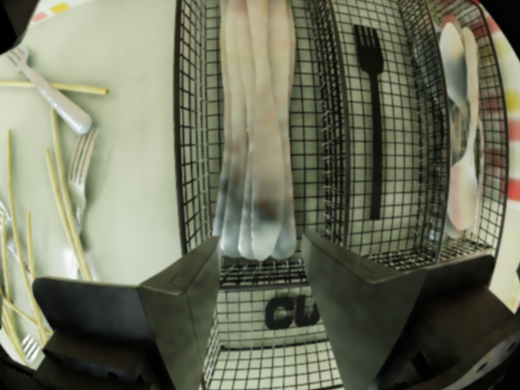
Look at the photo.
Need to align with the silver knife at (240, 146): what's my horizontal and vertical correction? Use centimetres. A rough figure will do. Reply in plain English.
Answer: 1cm to the left and 4cm up in the end effector's frame.
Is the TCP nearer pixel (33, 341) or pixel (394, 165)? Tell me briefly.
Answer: Closer one's pixel (394, 165).
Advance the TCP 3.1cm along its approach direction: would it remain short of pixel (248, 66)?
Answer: Yes.
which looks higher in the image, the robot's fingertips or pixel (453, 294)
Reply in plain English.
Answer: The robot's fingertips are higher in the image.
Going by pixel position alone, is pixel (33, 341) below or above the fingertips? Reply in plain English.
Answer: In the photo, pixel (33, 341) is below the fingertips.
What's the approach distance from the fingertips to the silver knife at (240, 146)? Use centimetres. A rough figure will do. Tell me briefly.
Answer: About 5cm along the axis.
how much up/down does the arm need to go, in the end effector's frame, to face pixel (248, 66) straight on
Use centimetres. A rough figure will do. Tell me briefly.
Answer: Moving 9cm up aligns it.
